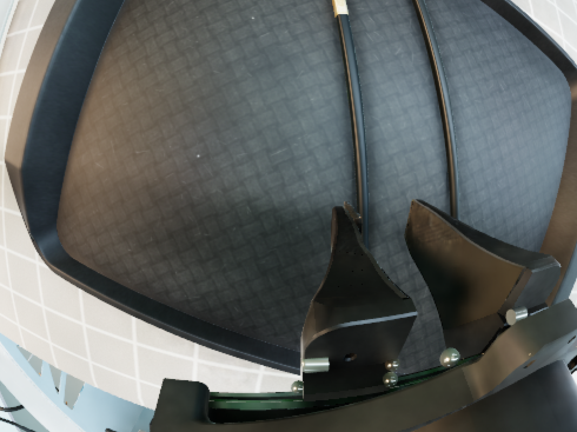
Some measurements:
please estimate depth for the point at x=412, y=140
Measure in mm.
about 153 mm
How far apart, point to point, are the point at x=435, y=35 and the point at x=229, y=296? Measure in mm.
about 205 mm
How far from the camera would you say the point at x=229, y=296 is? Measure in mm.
about 167 mm
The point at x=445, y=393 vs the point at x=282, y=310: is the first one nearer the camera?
yep
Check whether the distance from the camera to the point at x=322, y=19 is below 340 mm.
yep
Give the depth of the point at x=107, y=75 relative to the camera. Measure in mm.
about 138 mm
